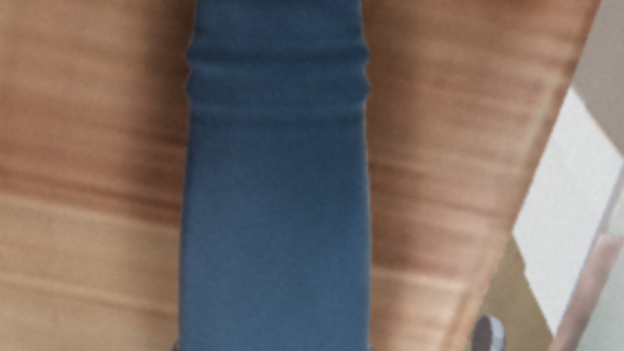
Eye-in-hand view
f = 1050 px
camera-to-spot at (218, 201) distance (inches): 4.4
the spot at (216, 13) camera distance (inches): 4.1
camera-to-spot at (308, 291) distance (inches): 4.6
camera-to-spot at (317, 158) distance (inches): 4.3
